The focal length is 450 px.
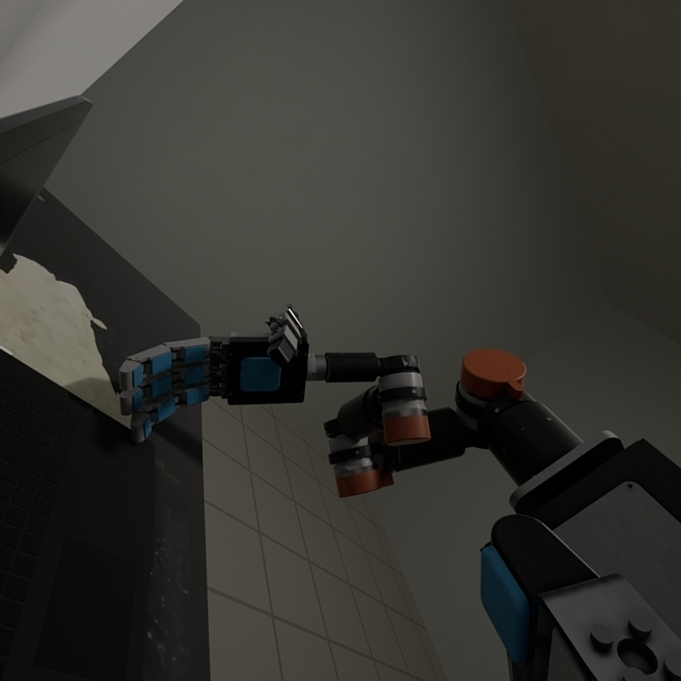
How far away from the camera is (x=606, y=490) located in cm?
61.7

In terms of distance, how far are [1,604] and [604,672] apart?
0.393 metres

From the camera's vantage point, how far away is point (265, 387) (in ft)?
2.163

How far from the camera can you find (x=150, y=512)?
503mm

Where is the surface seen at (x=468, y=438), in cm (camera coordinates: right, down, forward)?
(26.3, 20.0, 93.0)

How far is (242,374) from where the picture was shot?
642mm

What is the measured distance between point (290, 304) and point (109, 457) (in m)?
0.306

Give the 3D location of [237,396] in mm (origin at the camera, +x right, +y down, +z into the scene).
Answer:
(-149, 81, 657)

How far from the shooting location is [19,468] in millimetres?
401

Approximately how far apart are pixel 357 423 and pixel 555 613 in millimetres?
706

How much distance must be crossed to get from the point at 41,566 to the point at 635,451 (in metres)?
0.700

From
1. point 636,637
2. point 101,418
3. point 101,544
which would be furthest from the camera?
point 101,418

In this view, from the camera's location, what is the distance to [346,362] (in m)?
0.684

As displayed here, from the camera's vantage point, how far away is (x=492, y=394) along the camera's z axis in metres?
0.870

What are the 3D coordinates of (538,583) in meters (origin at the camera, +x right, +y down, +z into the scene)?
(0.045, 0.055, 0.104)

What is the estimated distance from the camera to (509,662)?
65.6cm

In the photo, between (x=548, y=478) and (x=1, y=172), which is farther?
(x=548, y=478)

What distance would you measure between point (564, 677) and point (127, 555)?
45.1 cm

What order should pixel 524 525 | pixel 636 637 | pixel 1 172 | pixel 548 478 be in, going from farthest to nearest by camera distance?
pixel 548 478
pixel 1 172
pixel 524 525
pixel 636 637

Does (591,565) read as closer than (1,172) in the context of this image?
No

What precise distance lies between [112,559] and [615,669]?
0.452 metres

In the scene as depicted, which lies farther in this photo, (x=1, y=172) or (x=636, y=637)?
(x=1, y=172)

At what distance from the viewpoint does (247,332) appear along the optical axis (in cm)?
66.0
